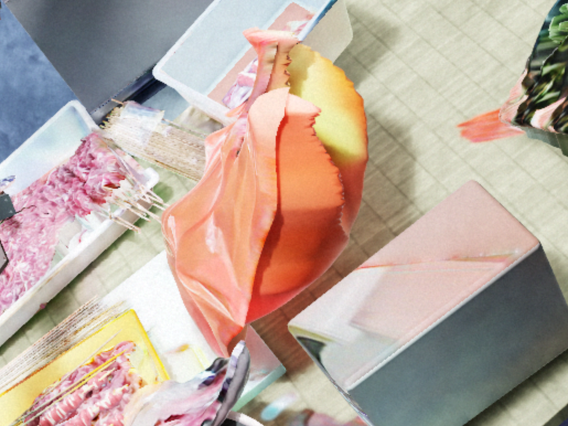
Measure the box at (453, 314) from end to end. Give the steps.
Actual size ≈ 26.5 cm
Edge pixels: (345, 400), (541, 246)
Apparent size = √((541 − 345)² + (400 − 246)²) = 249 px
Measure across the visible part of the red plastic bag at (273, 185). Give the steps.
Actual size ≈ 39.7 cm
Edge pixels: (205, 340), (329, 60)
Apparent size = √((329 − 205)² + (340 − 60)²) = 306 px
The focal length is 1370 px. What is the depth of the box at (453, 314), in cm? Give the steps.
Distance from the camera = focal length × actual size ÷ apparent size = 1370 × 26.5 ÷ 249 = 145.8 cm
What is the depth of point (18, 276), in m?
2.019
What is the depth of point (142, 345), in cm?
181.9
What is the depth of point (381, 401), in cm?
148.6
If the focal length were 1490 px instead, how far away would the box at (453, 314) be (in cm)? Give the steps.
Distance from the camera = focal length × actual size ÷ apparent size = 1490 × 26.5 ÷ 249 = 158.6 cm
